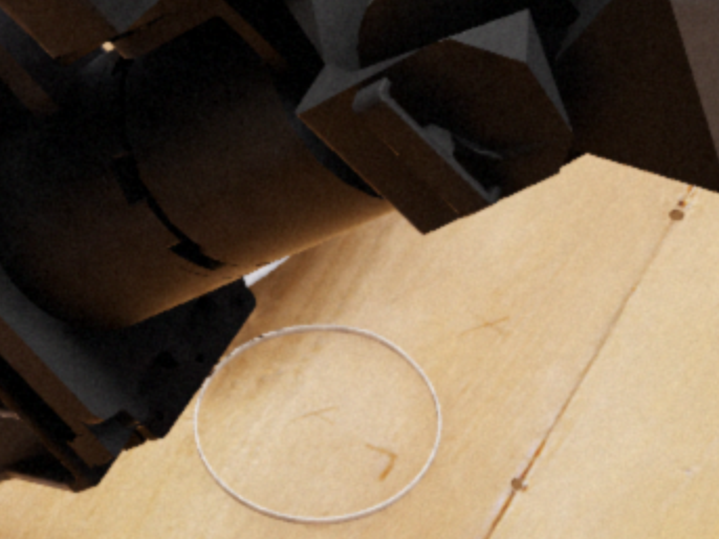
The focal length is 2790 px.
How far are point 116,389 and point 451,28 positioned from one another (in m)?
0.161

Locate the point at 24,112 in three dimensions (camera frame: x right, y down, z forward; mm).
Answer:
(-74, -35, 614)

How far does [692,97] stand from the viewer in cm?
49.3

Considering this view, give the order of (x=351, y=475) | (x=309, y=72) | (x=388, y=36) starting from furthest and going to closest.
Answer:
(x=351, y=475) → (x=309, y=72) → (x=388, y=36)

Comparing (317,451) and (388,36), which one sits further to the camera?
(317,451)

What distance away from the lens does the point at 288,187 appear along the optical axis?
0.554 m

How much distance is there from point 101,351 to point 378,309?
11.94 inches

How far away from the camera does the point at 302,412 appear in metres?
0.895

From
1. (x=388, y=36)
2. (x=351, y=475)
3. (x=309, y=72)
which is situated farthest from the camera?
(x=351, y=475)

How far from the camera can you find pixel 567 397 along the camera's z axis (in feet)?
2.952

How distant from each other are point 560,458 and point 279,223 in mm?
335

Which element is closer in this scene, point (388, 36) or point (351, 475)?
point (388, 36)

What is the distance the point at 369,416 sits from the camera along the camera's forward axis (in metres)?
0.894

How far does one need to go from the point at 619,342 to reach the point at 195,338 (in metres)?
0.289

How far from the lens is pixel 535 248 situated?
0.941 meters

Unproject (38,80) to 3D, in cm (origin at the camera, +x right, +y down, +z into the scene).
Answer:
(-6.9, -4.0, 59.6)

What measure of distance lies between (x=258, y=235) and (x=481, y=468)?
0.322m

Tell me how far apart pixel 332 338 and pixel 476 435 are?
0.061 m

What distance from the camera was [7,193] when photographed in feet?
1.993

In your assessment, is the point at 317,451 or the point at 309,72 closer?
the point at 309,72

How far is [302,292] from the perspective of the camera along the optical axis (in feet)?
3.044

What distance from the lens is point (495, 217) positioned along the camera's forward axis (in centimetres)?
95.1

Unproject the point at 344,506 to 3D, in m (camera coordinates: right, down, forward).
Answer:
(-0.005, 0.074, 0.870)
